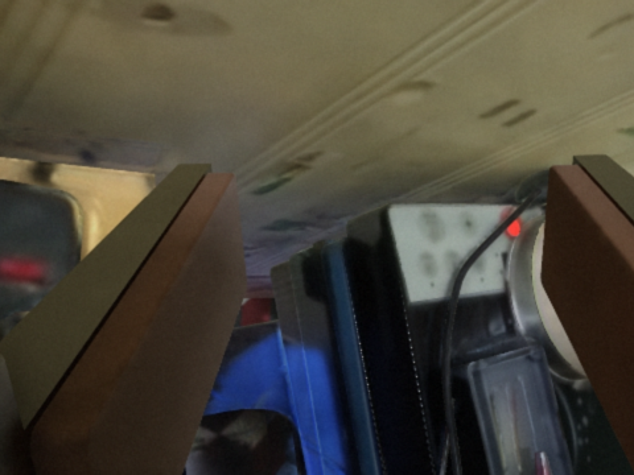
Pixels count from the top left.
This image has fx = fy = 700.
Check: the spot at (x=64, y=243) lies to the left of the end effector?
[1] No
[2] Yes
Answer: [2]
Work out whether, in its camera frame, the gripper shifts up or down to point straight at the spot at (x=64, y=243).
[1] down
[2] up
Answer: [1]
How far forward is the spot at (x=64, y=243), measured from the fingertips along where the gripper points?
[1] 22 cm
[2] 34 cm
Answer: [1]
